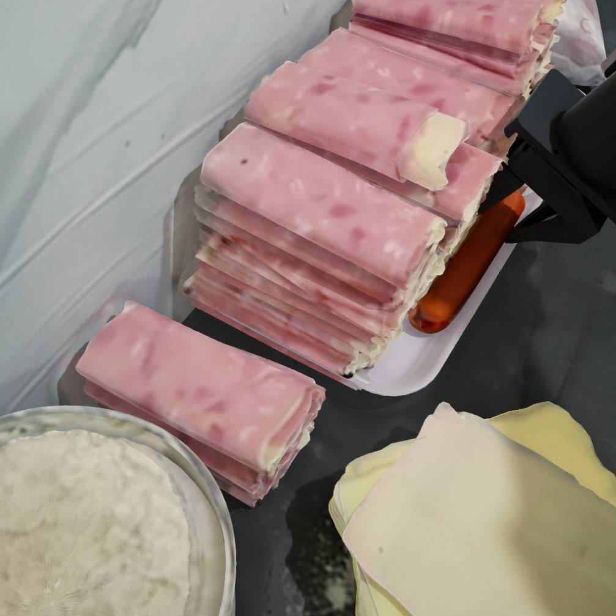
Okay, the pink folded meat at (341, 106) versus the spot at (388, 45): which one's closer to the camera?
the pink folded meat at (341, 106)
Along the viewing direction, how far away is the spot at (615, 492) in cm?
38.4 centimeters
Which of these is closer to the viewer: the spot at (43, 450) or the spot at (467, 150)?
the spot at (43, 450)
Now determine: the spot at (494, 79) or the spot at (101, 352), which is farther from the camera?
the spot at (494, 79)
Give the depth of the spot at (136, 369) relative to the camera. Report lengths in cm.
38.1 centimeters
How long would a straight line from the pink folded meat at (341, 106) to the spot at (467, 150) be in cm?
8.2 centimeters
